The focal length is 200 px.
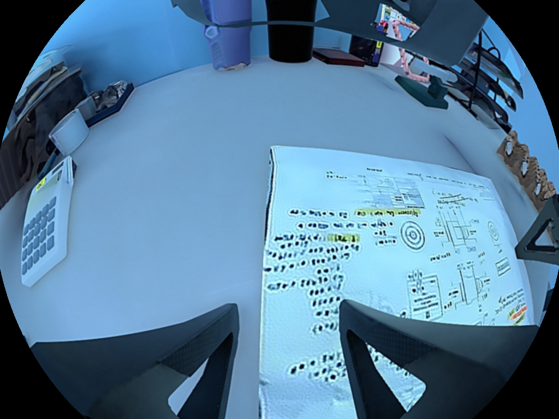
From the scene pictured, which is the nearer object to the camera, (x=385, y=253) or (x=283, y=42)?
(x=385, y=253)

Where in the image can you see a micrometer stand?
(427, 96)

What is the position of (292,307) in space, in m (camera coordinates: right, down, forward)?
(0.007, 0.050, 0.092)

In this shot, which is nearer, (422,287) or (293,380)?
(293,380)

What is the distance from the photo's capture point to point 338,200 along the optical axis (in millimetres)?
128

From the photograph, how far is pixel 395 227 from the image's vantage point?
118 millimetres

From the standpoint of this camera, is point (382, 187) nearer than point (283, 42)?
Yes

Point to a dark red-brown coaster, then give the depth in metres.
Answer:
[331, 56], 0.308 metres

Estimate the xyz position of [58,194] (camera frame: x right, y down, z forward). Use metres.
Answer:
(-0.227, -0.015, 0.108)

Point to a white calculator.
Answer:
[59, 176]

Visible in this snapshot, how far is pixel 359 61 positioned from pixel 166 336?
0.497 m

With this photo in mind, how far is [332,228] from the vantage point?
11.7 cm

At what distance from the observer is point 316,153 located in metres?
0.153

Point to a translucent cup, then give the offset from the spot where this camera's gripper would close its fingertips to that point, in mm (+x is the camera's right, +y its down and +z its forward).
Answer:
(78, 130), offset (-306, -167, 86)

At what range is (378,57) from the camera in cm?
33.0

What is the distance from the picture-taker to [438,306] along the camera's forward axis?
8.7 centimetres

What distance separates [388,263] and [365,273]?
0.058 feet

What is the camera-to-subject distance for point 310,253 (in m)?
0.108

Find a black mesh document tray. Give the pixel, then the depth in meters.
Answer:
[469, 91], 0.296 meters

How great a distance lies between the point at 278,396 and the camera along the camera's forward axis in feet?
0.214

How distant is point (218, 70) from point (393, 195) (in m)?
0.340

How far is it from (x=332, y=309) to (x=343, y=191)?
3.08 inches
